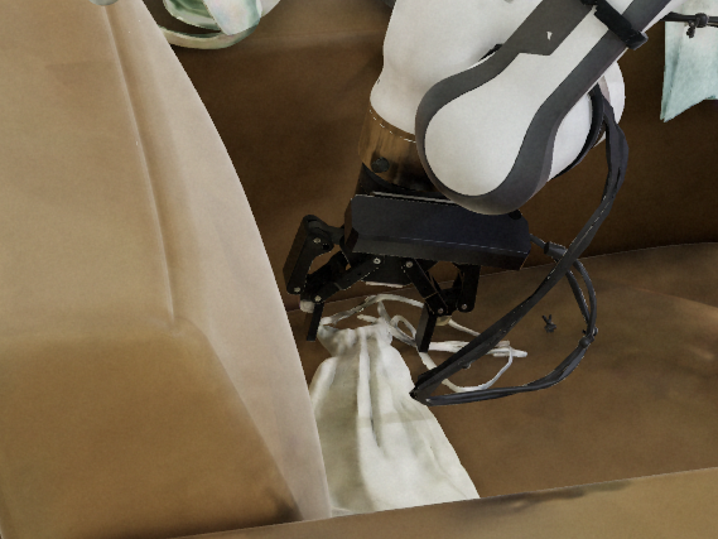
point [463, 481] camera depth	1.6m
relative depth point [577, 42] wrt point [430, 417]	-0.3m
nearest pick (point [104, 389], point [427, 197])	Point [104, 389]
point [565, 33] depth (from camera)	1.4m
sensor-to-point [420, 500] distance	1.5m
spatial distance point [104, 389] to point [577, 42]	0.4m
